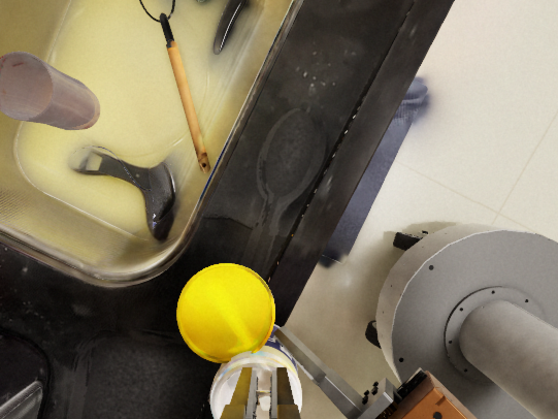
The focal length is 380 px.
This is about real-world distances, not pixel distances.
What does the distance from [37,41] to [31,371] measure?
15.94 inches

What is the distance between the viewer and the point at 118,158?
0.53m

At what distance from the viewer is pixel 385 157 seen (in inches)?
48.84

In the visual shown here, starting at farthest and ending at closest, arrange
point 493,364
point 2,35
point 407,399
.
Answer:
1. point 493,364
2. point 2,35
3. point 407,399

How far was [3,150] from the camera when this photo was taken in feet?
1.69

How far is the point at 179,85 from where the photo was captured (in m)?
0.52

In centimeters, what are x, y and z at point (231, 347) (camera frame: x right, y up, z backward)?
(-2.8, -8.1, -21.6)

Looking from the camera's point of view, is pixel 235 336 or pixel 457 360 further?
pixel 457 360

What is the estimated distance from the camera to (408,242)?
3.657 feet

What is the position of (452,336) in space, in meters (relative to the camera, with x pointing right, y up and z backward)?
(0.431, -0.319, -0.928)

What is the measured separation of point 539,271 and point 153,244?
91.6 cm

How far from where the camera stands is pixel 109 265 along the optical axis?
1.422 ft

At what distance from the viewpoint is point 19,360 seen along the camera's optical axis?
35.7 centimetres

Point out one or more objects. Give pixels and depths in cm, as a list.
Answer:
- pink drinking glass (22, 76): 44.7 cm
- black kitchen utensil (109, 161): 53.0 cm

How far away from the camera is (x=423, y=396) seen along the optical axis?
7.56 inches

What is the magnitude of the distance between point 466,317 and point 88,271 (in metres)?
0.87

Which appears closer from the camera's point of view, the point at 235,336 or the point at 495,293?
the point at 235,336

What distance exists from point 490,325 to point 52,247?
2.856 feet
